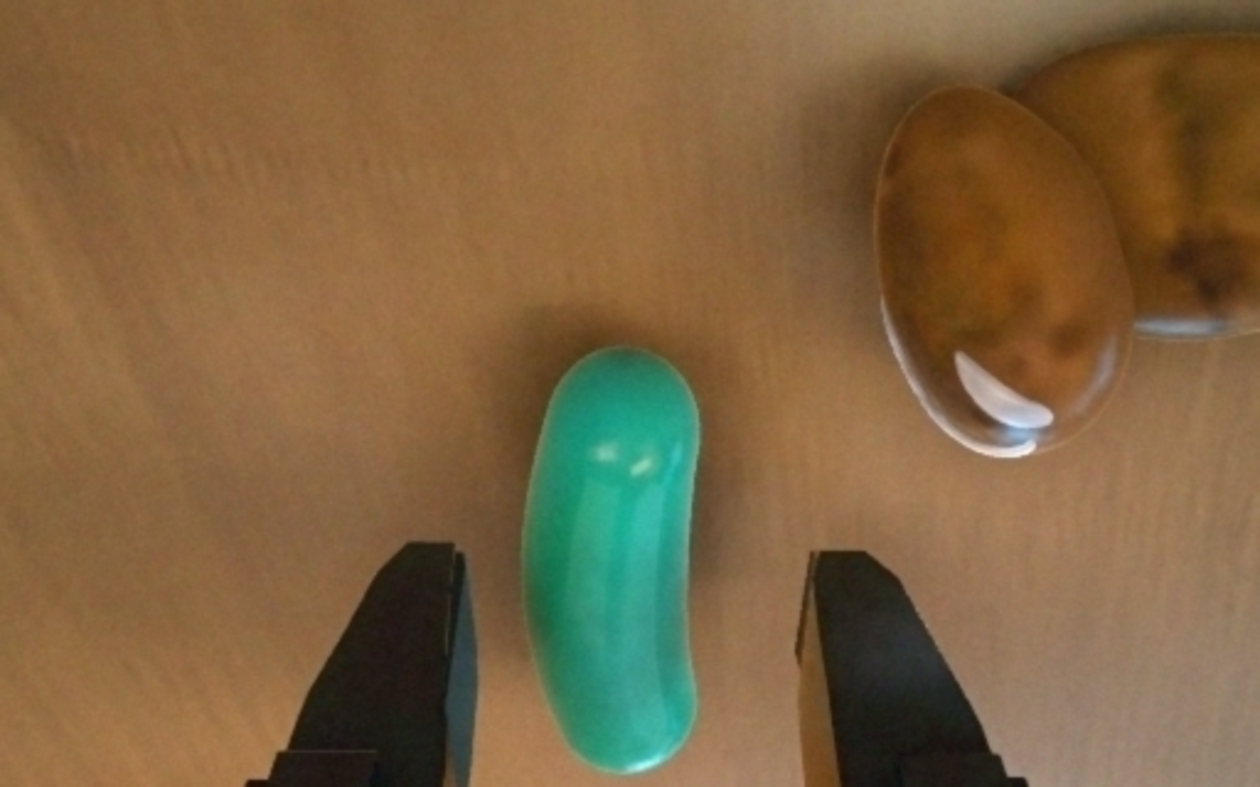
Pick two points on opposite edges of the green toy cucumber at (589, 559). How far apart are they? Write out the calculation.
True span ≈ 2.3 cm
Opposite edges: (522, 559), (688, 561)
Span in pixels = sqrt((688 - 522)^2 + (561 - 559)^2) = 166 px
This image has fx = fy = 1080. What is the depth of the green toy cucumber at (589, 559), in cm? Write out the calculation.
Depth = focal length * true span / span in pixels = 1080 * 2.3 / 166 = 15.0 cm
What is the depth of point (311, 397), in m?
0.15
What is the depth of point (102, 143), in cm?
13.3
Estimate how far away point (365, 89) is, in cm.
13.0
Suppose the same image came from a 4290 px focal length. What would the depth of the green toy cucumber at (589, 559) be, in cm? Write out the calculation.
Depth = focal length * true span / span in pixels = 4290 * 2.3 / 166 = 59.4 cm
